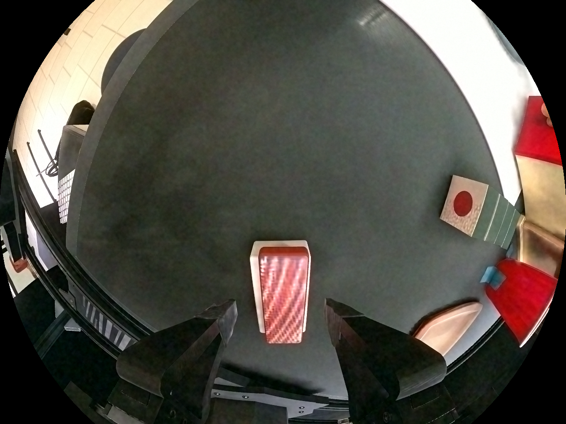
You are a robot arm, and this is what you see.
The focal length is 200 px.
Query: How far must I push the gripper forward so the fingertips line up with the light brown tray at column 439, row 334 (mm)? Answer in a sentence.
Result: The along-axis distance from the fingertips to the light brown tray at column 439, row 334 works out to 29 millimeters.
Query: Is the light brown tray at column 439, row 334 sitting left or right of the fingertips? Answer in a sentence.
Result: Aligning the TCP with the light brown tray at column 439, row 334 requires a shift to the right.
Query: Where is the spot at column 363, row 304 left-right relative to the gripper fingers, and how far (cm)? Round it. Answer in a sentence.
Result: The arm's lateral step to align the jaws with the spot at column 363, row 304 is 7 centimeters right.
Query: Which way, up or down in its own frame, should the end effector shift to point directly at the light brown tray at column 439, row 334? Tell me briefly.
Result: Move down.
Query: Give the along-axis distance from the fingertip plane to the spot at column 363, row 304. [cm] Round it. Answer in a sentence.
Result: Ignoring sideways offset, the spot at column 363, row 304 is ahead of the fingertips along the gripper's pointing direction by 3 centimeters.
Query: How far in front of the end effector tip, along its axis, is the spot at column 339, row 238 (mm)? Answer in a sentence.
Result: For the fingertips to be even with the spot at column 339, row 238, the arm must advance 24 millimeters.
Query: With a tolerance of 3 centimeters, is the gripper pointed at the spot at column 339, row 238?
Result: no
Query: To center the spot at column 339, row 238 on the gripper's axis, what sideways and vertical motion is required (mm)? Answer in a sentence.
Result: It's 40 millimeters right and 33 millimeters up in the gripper's frame.
